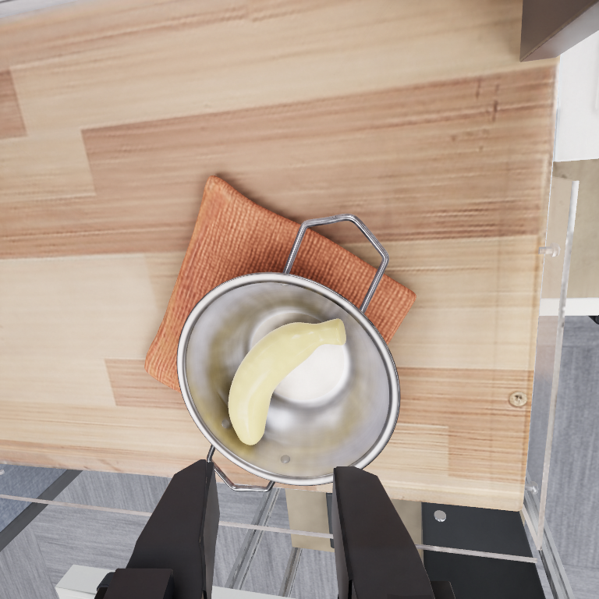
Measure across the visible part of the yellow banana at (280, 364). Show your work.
Actual span ≈ 6.1 cm
Endpoints: (231, 421), (317, 323)
Span in pixels = √((317 - 231)² + (421 - 323)²) = 130 px
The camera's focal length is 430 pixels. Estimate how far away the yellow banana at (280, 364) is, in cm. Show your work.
Distance from the camera = focal length × actual span / span in pixels = 430 × 6.1 / 130 = 20.2 cm
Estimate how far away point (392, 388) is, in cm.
17.1
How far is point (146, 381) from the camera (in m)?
0.246
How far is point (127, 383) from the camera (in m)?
0.250
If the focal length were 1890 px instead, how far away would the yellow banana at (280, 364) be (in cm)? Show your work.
Distance from the camera = focal length × actual span / span in pixels = 1890 × 6.1 / 130 = 88.7 cm
